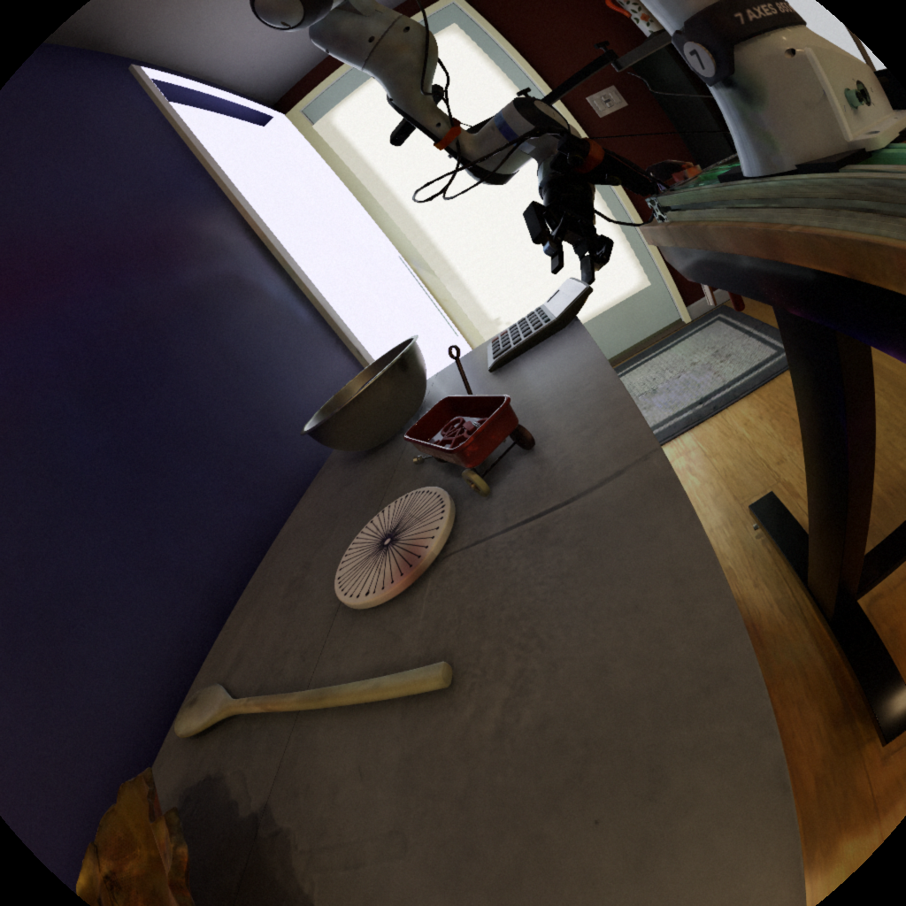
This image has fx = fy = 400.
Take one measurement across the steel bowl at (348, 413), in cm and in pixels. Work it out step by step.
Actual size ≈ 15.8 cm
Opposite edges: (326, 446), (425, 361)
Size in the image = √((425 − 326)² + (446 − 361)²) = 130 px
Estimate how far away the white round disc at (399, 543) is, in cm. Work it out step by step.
Actual size ≈ 9.9 cm
Opposite edges: (342, 601), (449, 494)
Size in the image = √((449 − 342)² + (601 − 494)²) = 151 px
Depth = focal length × actual size / size in the image = 400 × 9.9 / 151 = 26.2 cm
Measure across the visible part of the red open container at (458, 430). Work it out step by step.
Actual size ≈ 5.8 cm
Opposite edges: (434, 457), (493, 394)
Size in the image = √((493 − 434)² + (457 − 394)²) = 86 px
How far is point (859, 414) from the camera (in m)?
0.249
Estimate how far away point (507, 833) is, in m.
0.082
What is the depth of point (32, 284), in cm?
27.6
